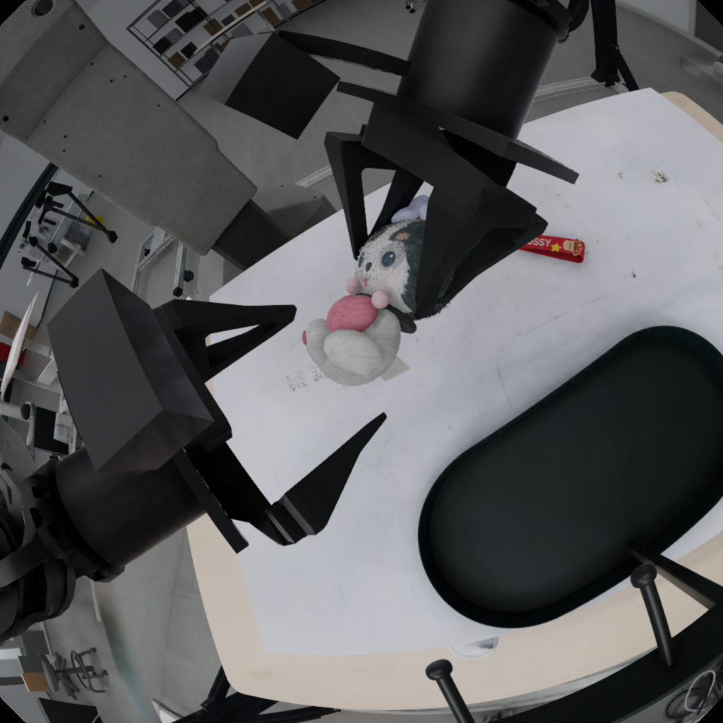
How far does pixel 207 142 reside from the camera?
432 millimetres

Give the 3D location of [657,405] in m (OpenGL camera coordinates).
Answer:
(0.241, -0.036, -0.201)

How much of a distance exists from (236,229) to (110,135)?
0.30 m

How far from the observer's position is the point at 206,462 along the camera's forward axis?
0.16m

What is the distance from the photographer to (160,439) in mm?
63

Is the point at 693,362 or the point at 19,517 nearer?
the point at 19,517

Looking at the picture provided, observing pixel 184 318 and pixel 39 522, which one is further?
pixel 184 318

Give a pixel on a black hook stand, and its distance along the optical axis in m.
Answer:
[650,460], 0.192 m

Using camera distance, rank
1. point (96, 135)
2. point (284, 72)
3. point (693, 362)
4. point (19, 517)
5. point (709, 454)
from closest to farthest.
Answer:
point (284, 72)
point (19, 517)
point (709, 454)
point (693, 362)
point (96, 135)

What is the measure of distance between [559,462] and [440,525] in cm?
10.9

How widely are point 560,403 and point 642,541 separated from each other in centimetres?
14.0

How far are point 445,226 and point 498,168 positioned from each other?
0.05 meters

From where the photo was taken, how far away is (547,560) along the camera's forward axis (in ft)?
0.68

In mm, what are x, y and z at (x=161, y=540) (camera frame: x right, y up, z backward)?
(-88, -79, -117)

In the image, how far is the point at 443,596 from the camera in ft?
0.69

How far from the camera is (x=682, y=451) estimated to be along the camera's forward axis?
18.0 centimetres

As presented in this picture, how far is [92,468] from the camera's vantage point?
10.1cm

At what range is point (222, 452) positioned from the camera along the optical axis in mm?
161

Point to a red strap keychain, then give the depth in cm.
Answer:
(539,243), 27.6 cm
